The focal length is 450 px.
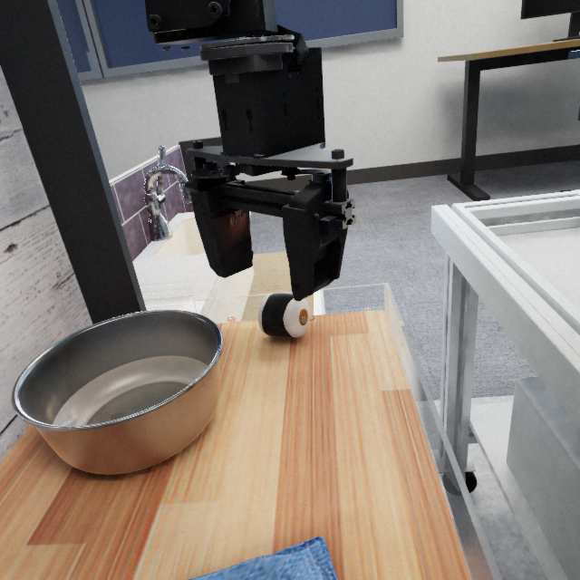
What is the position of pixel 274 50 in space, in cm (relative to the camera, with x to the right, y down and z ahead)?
(-0.6, -9.6, 17.9)

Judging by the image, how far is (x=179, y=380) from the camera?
0.32m

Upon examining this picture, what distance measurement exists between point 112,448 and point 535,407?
1.685 ft

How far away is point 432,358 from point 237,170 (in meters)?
1.13

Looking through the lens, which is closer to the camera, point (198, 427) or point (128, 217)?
point (198, 427)

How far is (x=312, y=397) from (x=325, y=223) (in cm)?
13.9

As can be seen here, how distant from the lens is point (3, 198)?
0.957 ft

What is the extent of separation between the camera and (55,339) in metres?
0.33

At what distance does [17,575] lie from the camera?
203mm

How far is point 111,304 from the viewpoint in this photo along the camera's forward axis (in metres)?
0.38

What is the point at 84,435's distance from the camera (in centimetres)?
22.1

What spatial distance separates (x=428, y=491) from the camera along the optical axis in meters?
0.22

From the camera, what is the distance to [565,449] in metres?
0.49

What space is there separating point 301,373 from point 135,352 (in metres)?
0.12

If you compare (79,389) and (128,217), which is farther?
(128,217)

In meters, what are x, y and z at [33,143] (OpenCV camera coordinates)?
(-0.184, -0.105, 0.321)

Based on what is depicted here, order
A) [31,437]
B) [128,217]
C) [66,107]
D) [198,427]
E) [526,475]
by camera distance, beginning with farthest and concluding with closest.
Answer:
1. [526,475]
2. [128,217]
3. [66,107]
4. [31,437]
5. [198,427]
